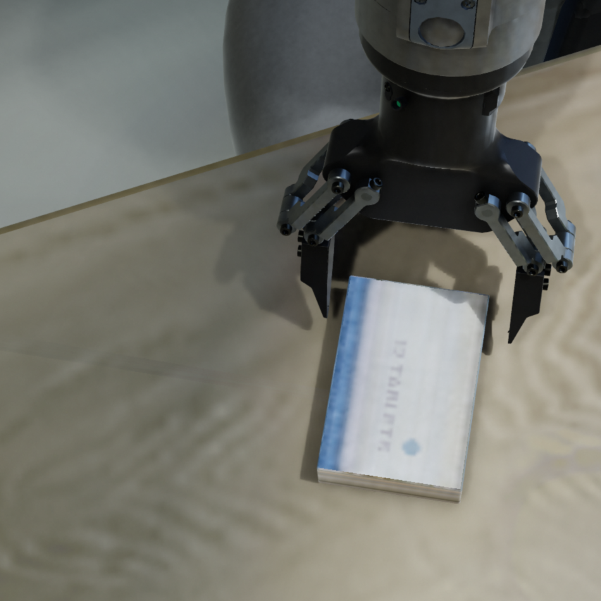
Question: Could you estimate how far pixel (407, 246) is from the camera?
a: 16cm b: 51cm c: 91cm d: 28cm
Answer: c

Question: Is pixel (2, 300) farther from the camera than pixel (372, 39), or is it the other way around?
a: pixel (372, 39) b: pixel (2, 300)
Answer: b

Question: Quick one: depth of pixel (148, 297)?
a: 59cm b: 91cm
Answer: b

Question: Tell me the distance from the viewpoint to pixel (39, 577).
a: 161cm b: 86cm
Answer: b

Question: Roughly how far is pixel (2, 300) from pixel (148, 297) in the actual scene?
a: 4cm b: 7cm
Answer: b

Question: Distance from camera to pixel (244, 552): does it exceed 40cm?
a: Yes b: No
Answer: a

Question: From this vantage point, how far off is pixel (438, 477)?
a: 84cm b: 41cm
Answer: a

